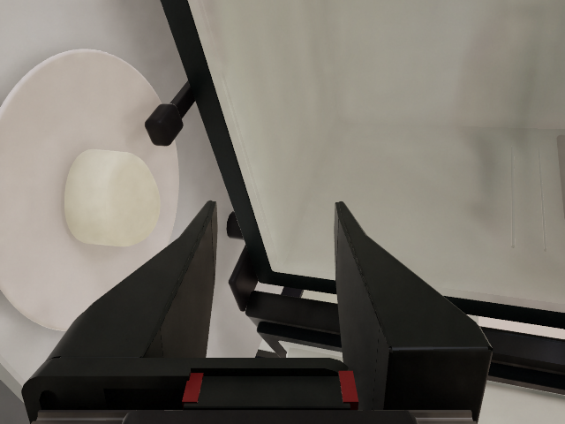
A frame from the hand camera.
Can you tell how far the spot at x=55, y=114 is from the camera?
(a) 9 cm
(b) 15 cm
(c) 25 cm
(c)
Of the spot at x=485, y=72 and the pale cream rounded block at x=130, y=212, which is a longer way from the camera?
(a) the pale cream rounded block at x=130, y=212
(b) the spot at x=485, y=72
(b)
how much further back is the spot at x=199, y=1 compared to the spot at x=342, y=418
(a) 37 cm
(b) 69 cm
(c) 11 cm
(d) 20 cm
(d)
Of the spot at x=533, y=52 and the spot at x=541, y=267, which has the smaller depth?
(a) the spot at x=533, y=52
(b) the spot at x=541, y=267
(b)
